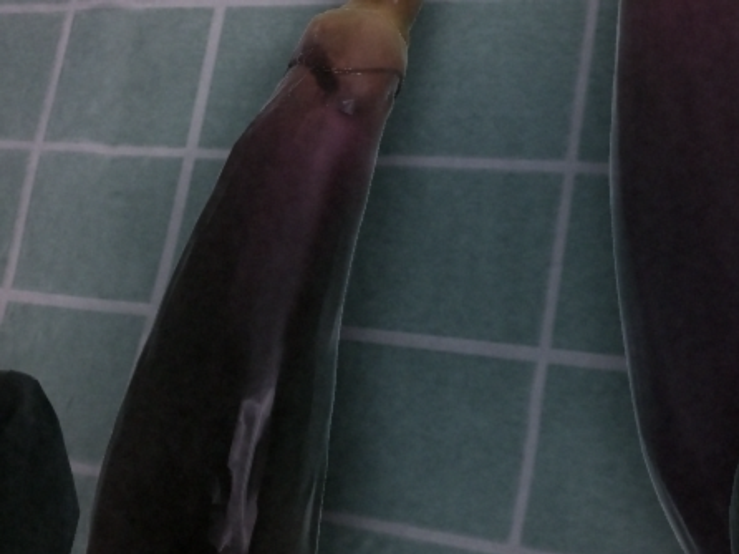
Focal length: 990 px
distance from fingertips to the dark purple eggplant seen at (179, 460)? [cm] Return JSON.
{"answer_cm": 8.0}

distance from fingertips to the spot at (204, 417)? [cm] Return JSON.
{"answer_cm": 7.9}

distance from fingertips to the spot at (418, 486)? [cm] Return JSON.
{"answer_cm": 9.6}

distance from fingertips to the spot at (655, 38)? [cm] Return JSON.
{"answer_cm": 9.4}

